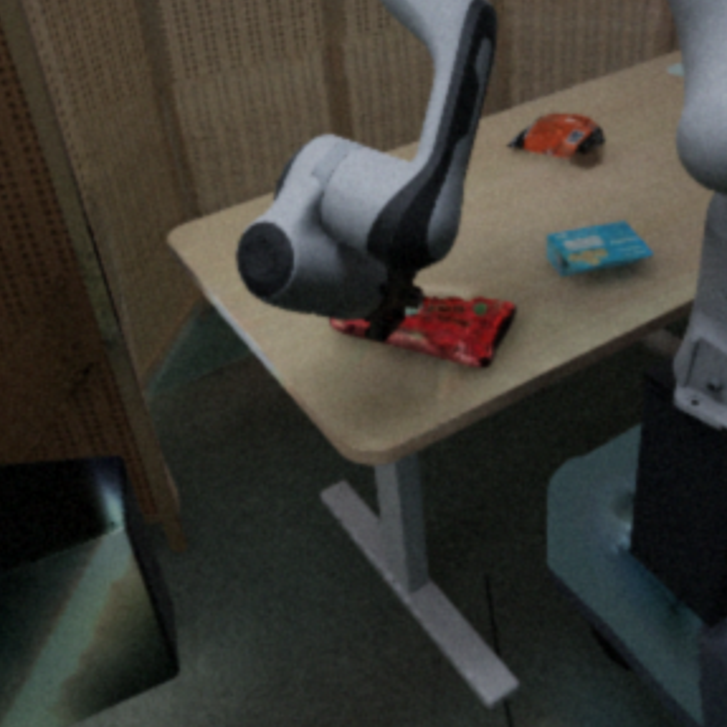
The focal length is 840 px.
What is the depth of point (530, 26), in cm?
235.7
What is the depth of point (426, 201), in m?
0.739
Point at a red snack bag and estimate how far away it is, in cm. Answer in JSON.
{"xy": [457, 328], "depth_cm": 107.8}
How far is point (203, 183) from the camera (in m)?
2.390
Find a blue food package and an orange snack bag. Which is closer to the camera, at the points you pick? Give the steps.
Blue food package: at (586, 249), depth ~ 118.4 cm
Orange snack bag: at (538, 135), depth ~ 153.2 cm
Compare the depths: 118.4 < 153.2
Closer to the camera: blue food package
